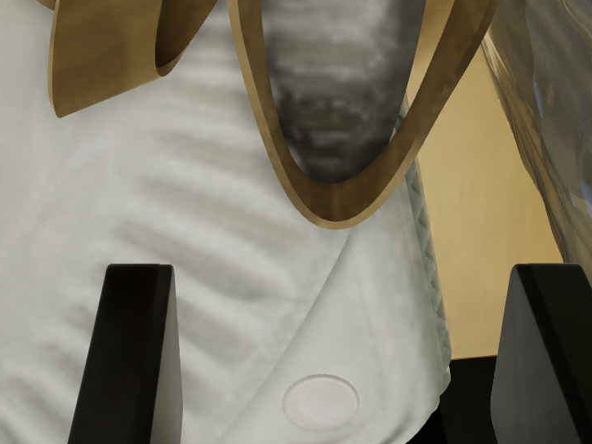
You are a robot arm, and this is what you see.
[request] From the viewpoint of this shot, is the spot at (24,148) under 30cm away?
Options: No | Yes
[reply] Yes
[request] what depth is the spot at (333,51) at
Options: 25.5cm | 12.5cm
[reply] 12.5cm
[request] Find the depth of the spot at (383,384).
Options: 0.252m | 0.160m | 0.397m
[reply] 0.160m
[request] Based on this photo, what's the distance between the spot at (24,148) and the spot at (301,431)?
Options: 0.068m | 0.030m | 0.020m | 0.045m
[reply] 0.068m
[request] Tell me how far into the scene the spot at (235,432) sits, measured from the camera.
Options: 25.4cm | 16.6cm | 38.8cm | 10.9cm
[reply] 16.6cm
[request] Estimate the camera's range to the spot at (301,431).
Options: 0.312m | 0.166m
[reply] 0.166m
